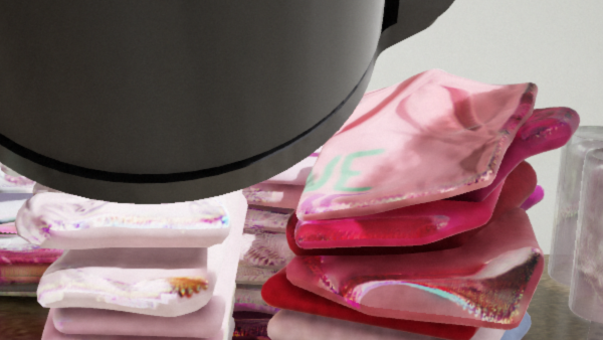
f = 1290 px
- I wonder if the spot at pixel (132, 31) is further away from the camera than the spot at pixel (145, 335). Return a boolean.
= false
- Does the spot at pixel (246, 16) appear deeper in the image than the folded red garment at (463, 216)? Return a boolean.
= false
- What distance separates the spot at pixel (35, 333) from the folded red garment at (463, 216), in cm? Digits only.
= 37.3
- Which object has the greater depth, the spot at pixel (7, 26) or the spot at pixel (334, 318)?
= spot at pixel (334, 318)
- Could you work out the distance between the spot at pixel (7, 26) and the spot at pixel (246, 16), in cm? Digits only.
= 5.2
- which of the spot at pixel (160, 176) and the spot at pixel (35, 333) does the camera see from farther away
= spot at pixel (35, 333)
